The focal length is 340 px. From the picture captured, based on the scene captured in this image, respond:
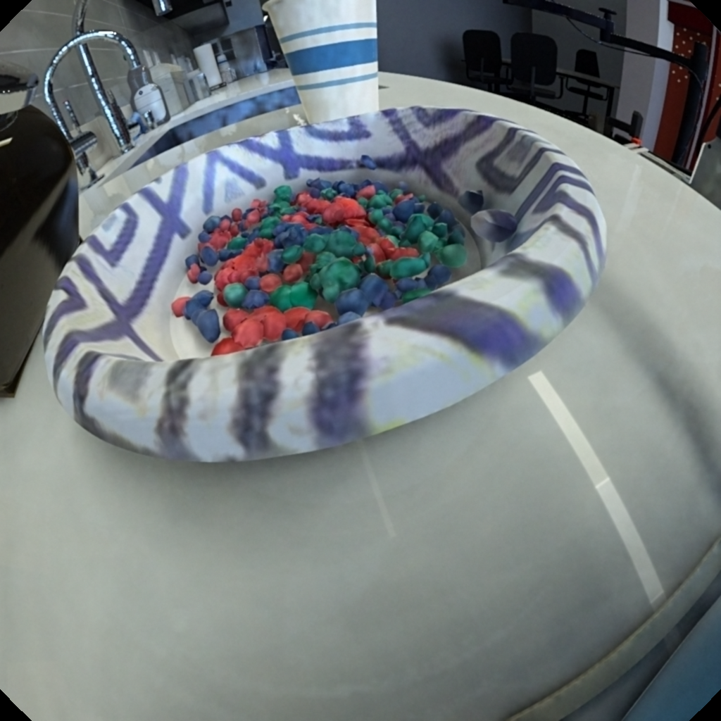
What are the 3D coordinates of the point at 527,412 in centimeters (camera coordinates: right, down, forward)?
(3.5, 1.1, 6.4)

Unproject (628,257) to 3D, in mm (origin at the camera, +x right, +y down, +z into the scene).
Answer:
(96, -37, 89)

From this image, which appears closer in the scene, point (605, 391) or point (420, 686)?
point (420, 686)

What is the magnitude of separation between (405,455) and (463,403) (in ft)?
0.055

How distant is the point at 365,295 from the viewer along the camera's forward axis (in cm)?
8.2

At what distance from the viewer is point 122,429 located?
3.5 cm

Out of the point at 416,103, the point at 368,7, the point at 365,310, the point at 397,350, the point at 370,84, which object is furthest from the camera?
the point at 416,103

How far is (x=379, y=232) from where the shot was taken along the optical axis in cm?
10.0

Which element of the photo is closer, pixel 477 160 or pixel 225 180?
pixel 477 160

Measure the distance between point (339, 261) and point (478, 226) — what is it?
0.035 meters

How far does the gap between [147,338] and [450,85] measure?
0.460 metres

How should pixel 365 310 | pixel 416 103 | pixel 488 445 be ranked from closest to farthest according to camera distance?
pixel 488 445 < pixel 365 310 < pixel 416 103

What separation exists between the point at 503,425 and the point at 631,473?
0.032 meters

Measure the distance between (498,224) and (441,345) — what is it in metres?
0.051

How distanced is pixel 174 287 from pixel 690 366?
0.542ft

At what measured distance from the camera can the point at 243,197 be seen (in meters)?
0.123

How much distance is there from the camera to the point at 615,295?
8.0 cm

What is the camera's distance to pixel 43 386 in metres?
0.091

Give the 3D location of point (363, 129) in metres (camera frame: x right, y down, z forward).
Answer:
(0.001, -0.094, 0.115)

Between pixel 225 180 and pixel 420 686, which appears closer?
pixel 420 686

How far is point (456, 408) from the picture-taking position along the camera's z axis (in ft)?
0.221

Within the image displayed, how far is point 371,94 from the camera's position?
0.203 m

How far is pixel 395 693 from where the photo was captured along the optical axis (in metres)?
0.036
